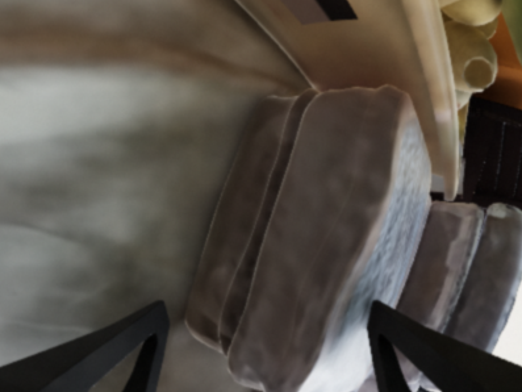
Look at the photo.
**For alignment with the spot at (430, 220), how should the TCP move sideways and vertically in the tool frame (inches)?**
4.4 right, then 0.6 up

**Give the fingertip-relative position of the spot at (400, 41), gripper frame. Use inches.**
2.1 right, then 4.4 up, then 0.9 forward

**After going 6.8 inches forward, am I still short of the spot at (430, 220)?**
No.

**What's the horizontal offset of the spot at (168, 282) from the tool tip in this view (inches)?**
1.8 left

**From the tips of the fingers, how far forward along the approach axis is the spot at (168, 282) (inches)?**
0.6

